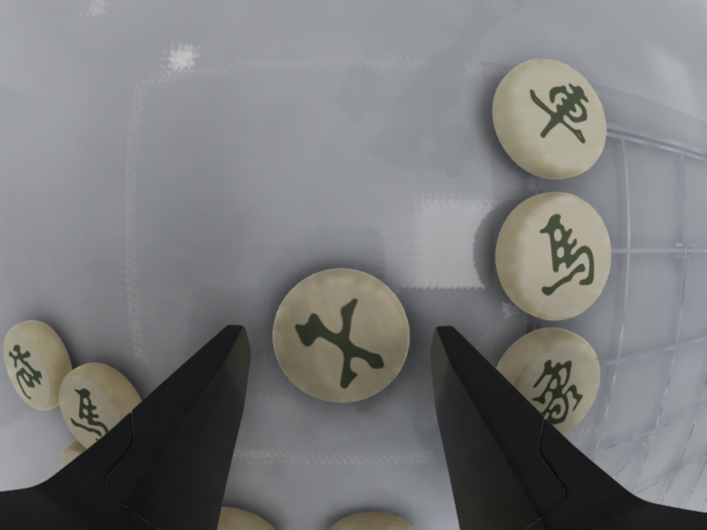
Prompt: If I'm looking through this camera, how far away is the surface at [595, 264]? (Unit: centimetres)
Response: 8.1 centimeters from the camera.

Prompt: Left or right: which way must the jaws travel to line up with the surface at [531, 110]?
Response: From what I can see, right.

Prompt: what's the side-to-side gap from the fingers to the surface at [632, 357]
(Unit: centimetres)
Response: Around 11.0 centimeters right.

